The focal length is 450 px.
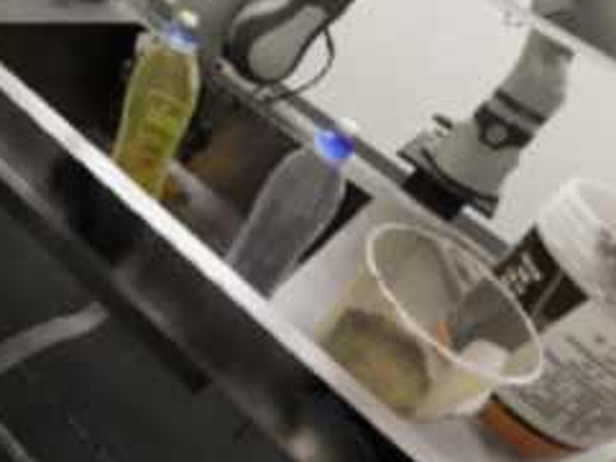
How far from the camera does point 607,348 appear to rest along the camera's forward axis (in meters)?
0.44

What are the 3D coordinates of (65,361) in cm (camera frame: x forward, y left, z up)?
(115.0, 69.8, -36.8)

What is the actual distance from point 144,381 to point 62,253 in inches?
30.56

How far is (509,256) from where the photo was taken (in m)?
0.54

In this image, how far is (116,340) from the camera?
4.201 ft

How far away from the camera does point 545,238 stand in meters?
0.49

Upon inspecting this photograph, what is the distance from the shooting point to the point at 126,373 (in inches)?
48.24

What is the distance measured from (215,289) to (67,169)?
0.18 m

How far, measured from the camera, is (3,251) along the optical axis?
1.28m

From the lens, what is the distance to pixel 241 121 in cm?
85.7

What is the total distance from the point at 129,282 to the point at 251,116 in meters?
0.52

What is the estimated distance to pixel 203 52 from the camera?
67.2 centimetres

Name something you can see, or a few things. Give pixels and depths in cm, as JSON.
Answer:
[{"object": "clear dish soap bottle", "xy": [256, 261], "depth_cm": 37.8}, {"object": "yellow dish soap bottle", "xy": [159, 77], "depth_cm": 35.5}, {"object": "translucent plastic container", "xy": [405, 333], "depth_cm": 30.5}]

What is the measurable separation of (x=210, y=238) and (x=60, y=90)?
0.41 metres

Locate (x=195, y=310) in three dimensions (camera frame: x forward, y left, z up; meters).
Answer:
(0.379, 0.105, -0.070)
